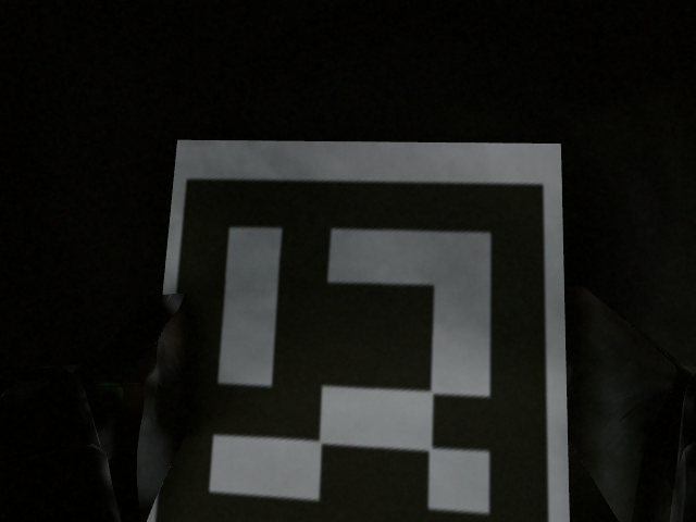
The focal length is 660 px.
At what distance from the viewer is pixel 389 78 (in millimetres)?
136

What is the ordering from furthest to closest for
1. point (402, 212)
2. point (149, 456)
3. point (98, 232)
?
point (98, 232), point (402, 212), point (149, 456)

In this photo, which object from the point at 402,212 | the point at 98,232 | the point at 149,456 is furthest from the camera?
the point at 98,232

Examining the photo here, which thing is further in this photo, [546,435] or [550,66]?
[550,66]

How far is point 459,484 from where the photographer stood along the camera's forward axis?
99mm

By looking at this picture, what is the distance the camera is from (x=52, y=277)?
0.405 ft

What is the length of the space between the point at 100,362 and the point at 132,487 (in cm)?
1.6

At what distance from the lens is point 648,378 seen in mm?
83

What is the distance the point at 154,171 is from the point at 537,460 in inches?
3.56

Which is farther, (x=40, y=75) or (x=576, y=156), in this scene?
(x=576, y=156)

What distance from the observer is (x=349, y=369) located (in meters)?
0.104

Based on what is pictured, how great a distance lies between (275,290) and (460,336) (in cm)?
3.1

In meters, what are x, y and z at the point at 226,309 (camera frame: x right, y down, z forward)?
(-0.020, 0.008, 0.108)

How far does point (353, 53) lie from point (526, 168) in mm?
47

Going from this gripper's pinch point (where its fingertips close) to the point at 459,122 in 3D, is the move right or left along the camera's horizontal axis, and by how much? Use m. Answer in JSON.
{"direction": "right", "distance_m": 0.019}

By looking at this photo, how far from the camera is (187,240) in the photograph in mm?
110

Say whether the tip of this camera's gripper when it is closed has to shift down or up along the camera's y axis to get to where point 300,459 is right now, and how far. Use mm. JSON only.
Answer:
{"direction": "down", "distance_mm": 18}

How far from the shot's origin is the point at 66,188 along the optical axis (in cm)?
12.1

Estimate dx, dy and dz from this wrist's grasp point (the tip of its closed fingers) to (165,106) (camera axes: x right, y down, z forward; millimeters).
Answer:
(-40, -43, 6)

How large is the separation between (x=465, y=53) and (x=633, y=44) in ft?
0.103

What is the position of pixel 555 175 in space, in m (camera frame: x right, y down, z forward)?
(0.034, -0.014, 0.108)

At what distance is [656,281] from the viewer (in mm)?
141

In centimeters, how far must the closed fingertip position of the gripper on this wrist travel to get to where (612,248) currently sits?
6.0

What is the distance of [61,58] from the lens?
0.350 feet

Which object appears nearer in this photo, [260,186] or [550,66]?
[260,186]

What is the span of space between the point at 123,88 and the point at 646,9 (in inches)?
3.73

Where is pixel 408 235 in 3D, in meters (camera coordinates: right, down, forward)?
(0.010, -0.004, 0.108)
